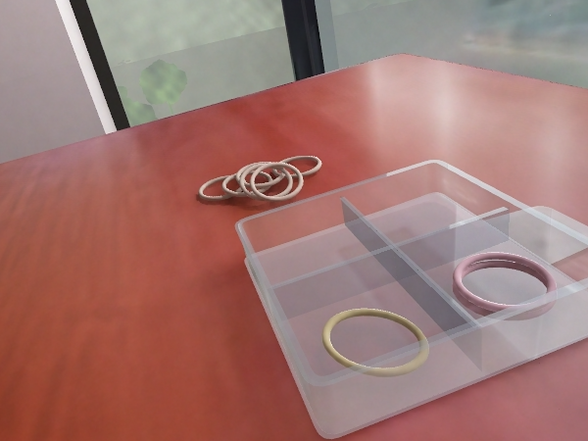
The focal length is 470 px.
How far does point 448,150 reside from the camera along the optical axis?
18.5 centimetres

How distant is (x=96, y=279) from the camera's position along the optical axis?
148 mm

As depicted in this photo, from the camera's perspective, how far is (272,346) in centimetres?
11.0

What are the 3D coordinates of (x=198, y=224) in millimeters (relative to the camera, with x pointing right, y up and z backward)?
(-35, -1, -168)

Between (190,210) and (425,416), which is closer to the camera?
(425,416)

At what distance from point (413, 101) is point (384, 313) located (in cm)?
16.6

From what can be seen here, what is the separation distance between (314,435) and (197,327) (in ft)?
0.144

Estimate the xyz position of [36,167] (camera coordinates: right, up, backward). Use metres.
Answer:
(-0.153, 0.032, -0.267)

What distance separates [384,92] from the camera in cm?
26.7

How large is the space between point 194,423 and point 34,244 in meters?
0.121

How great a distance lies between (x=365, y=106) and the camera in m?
0.252

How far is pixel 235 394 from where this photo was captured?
100mm

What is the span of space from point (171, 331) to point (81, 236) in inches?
3.11

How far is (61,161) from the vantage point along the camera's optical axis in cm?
26.9

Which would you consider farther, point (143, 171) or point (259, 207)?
point (143, 171)

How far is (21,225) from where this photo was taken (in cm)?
19.6

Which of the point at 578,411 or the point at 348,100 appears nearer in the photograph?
the point at 578,411
